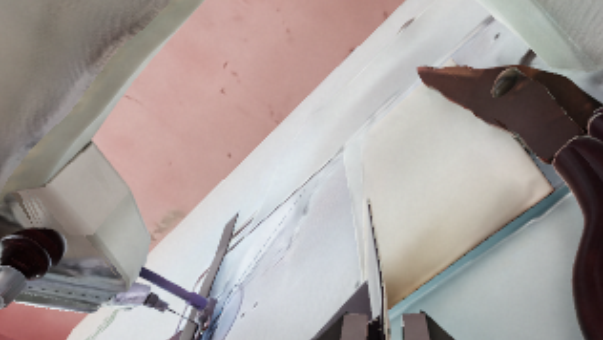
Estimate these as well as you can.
closer to camera (the spot at pixel 197,304 vs the machine tension knob @ 0,281)	The machine tension knob @ 0,281.
measured distance the spot at pixel 0,293 to the spot at pixel 151,232	79.1 cm.
the spot at pixel 31,130 rearward offset from the spot at pixel 588,52	6.7 cm.
